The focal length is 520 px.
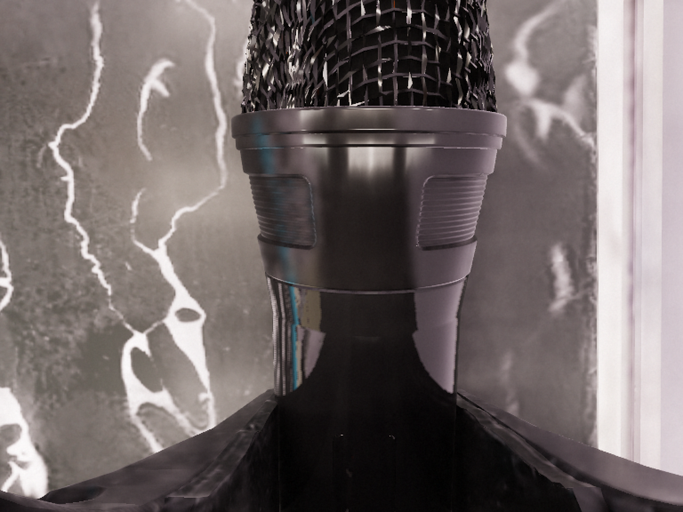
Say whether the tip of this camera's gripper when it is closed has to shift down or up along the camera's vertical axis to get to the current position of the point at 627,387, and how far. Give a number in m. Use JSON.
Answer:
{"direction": "down", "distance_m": 0.023}

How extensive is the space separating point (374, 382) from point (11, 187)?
12.3cm

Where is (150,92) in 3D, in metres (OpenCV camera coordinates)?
(-0.054, -0.046, 0.148)

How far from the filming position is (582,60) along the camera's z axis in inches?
5.87

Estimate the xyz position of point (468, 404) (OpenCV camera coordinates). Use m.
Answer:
(0.025, 0.030, 0.104)

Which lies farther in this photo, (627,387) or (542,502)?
(627,387)

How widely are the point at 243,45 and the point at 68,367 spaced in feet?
0.342

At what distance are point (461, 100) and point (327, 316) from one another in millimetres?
40

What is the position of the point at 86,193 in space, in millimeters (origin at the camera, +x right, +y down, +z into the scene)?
(-72, -18, 149)

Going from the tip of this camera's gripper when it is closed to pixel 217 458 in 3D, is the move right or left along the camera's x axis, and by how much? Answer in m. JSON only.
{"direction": "left", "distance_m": 0.021}

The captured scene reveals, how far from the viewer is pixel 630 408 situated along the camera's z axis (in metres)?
0.204

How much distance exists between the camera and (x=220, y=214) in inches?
5.87

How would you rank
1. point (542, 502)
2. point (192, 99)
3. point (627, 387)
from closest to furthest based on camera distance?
point (542, 502)
point (192, 99)
point (627, 387)

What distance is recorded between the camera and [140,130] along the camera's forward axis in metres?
0.148

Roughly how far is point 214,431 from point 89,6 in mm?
128

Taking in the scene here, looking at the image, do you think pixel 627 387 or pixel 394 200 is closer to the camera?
pixel 394 200

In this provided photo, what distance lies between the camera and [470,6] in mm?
81

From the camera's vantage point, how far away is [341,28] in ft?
0.253

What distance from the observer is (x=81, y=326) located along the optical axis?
0.150 meters

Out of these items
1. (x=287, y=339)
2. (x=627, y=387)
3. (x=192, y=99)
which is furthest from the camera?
(x=627, y=387)

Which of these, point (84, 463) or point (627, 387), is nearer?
point (84, 463)

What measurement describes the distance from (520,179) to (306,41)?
92 millimetres

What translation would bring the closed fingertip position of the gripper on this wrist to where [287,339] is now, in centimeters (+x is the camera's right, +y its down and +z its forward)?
(-1.4, -1.3, -2.6)

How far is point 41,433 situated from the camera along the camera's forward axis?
15.1 cm

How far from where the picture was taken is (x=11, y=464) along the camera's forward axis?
0.151 metres

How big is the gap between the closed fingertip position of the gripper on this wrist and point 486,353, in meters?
0.049
